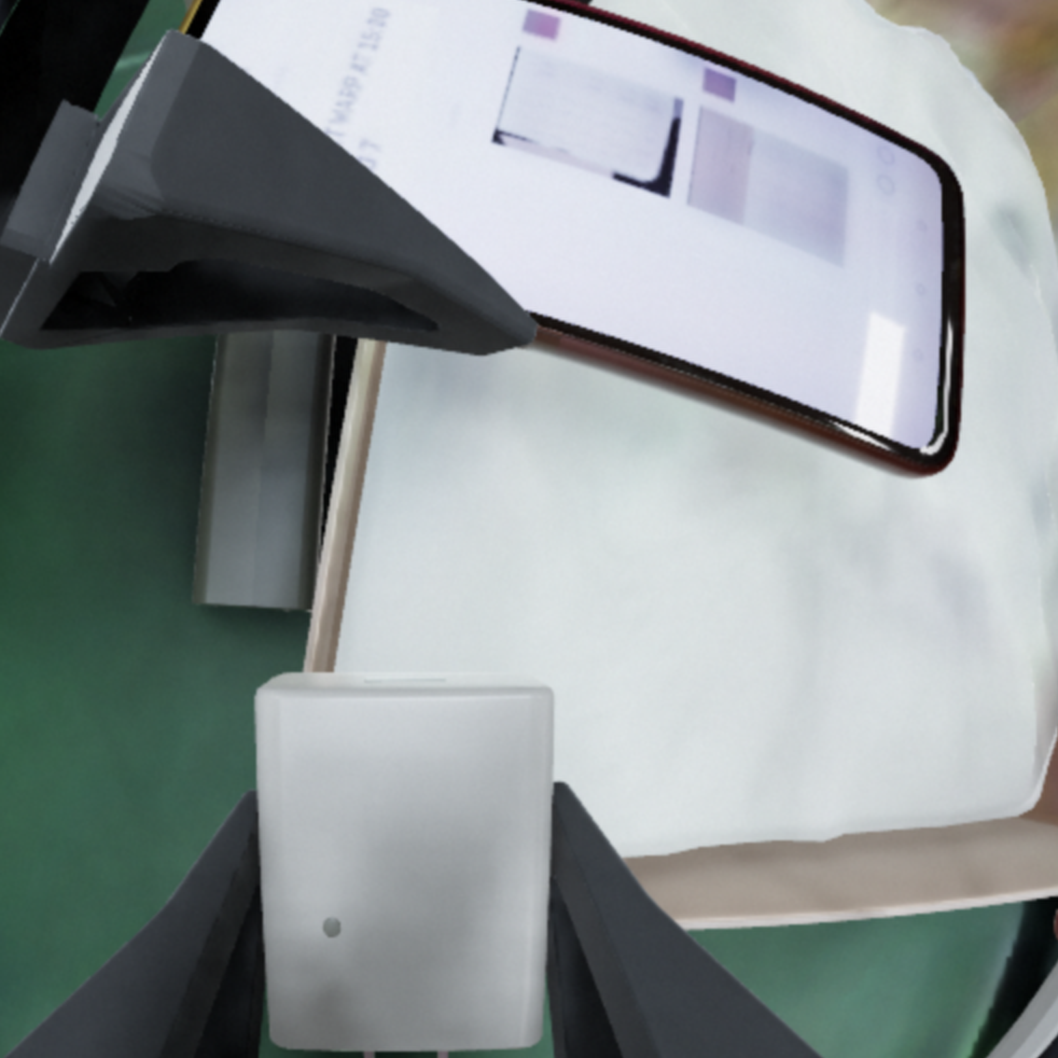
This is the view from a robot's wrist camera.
For a 6 cm opening, is the white charger plug @ column 360, row 781 narrow enough?
yes
